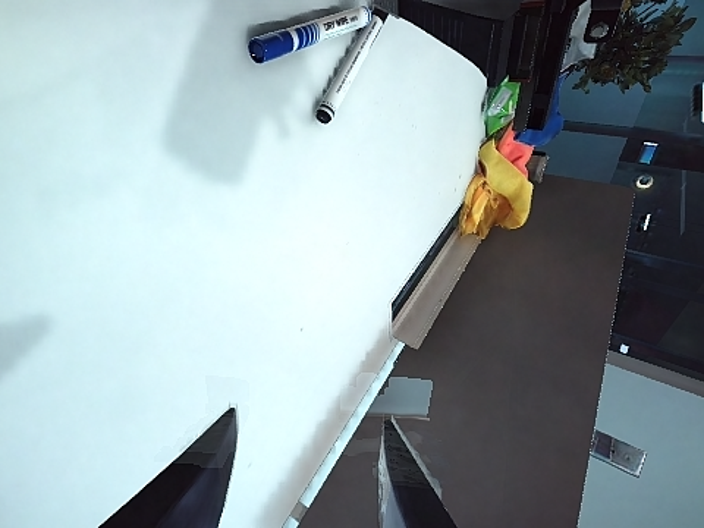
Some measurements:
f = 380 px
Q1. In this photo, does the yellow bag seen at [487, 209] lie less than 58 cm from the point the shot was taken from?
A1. no

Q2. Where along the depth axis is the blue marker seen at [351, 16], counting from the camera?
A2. 30.5 cm

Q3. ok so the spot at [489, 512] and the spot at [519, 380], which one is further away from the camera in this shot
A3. the spot at [519, 380]

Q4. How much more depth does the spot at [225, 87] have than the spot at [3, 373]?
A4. 6.0 cm

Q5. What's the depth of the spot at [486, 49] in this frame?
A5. 16.8 cm

